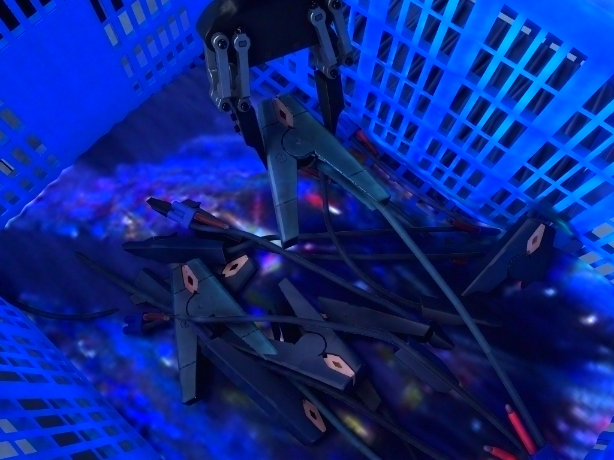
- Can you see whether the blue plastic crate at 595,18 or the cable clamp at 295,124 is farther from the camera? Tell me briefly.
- The cable clamp is deeper.
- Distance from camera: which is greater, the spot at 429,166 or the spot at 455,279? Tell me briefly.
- It's the spot at 429,166.
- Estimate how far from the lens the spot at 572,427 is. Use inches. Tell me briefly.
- Roughly 17.1 in.
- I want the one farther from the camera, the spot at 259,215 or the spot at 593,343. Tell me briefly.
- The spot at 259,215 is farther.
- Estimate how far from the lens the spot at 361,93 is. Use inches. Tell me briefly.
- The camera is 22.0 in from the spot at 361,93.
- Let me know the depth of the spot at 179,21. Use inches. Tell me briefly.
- The depth is 23.3 in.
